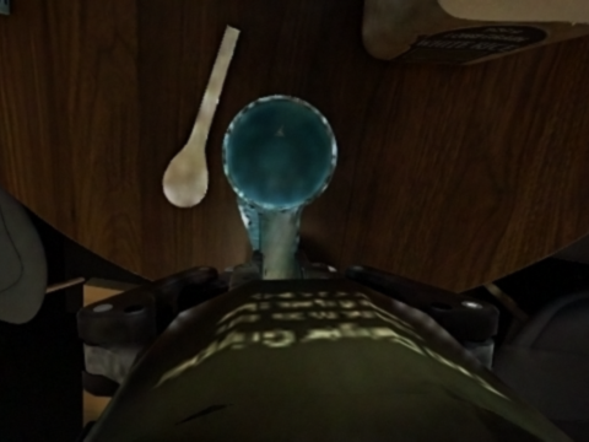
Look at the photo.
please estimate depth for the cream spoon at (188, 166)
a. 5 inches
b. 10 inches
b
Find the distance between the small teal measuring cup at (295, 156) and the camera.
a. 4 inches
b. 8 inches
b
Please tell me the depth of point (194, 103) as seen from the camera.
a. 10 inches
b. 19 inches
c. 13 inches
a
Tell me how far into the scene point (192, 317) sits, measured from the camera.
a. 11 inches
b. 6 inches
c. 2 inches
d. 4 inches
c
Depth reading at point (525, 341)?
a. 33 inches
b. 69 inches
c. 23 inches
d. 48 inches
d
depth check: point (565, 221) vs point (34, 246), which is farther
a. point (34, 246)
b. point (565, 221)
a
